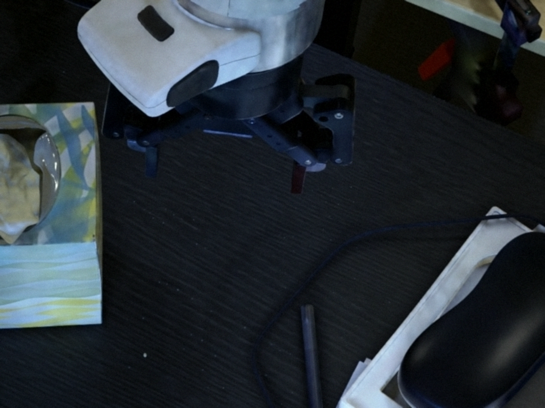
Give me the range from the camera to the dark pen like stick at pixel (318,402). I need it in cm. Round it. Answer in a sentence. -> From where the picture was taken, the dark pen like stick at pixel (318,402) is about 104 cm away.
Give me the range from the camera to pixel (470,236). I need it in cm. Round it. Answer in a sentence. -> From where the picture was taken, pixel (470,236) is about 111 cm away.
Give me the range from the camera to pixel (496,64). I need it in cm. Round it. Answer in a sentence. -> From where the picture was taken, pixel (496,64) is about 123 cm away.
